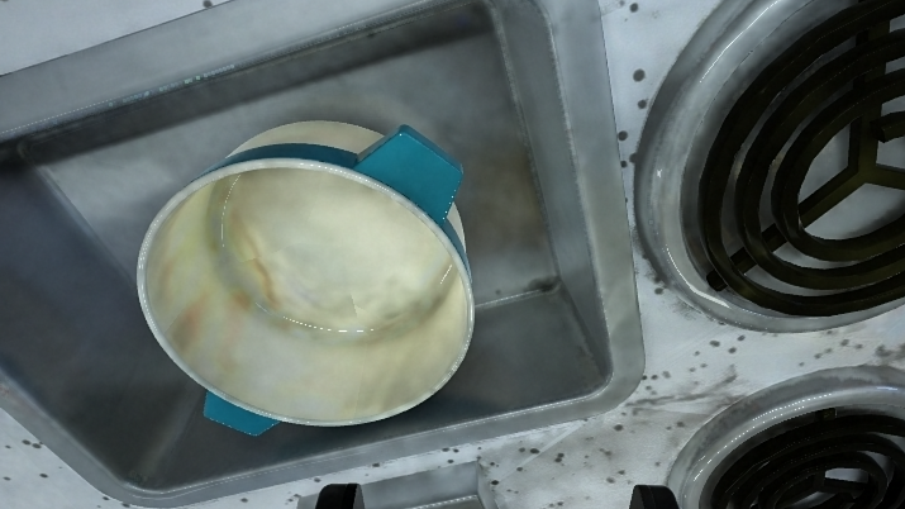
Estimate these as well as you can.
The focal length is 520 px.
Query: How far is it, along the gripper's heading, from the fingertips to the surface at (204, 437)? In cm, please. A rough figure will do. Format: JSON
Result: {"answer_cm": 11}
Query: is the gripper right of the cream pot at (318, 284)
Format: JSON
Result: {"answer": true}
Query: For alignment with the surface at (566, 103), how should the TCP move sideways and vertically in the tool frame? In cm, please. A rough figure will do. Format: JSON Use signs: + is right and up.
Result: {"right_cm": 2, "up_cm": 6}
